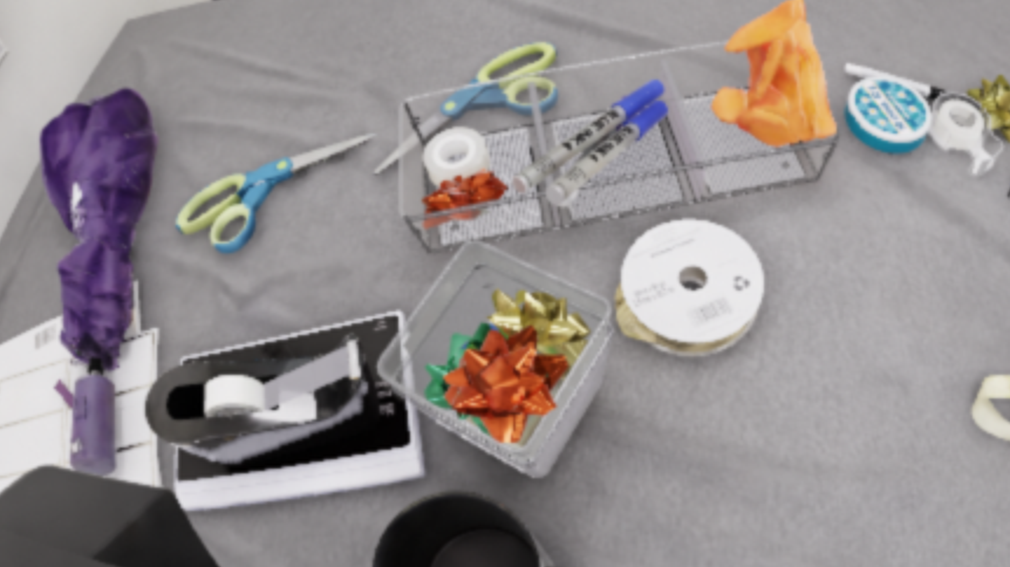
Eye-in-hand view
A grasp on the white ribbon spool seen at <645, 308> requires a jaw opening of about 4 inches.
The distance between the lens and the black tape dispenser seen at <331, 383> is 16 inches.
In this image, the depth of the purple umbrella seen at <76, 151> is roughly 21 inches.
